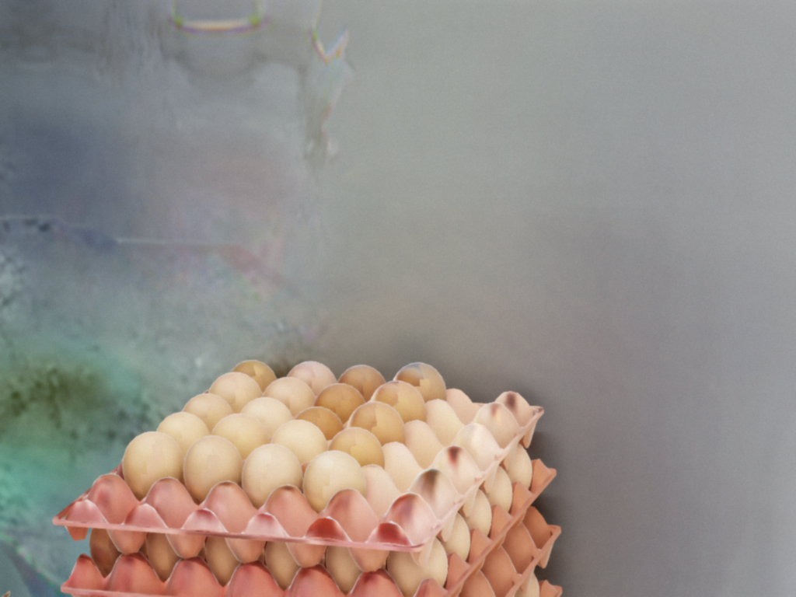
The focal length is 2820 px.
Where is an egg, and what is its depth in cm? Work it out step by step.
Location: (331, 478)
Edge pixels: (303, 488), (362, 469)
Size in the image = √((362 - 303)² + (488 - 469)²) = 62 px
True size ≈ 4.4 cm
Distance = focal length · true size / size in the image = 2820 · 4.4 / 62 = 200.1 cm
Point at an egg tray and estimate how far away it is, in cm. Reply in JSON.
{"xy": [449, 452], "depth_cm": 204.2}
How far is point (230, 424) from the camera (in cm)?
206.6
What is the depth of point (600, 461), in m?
2.19
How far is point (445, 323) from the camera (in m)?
2.21
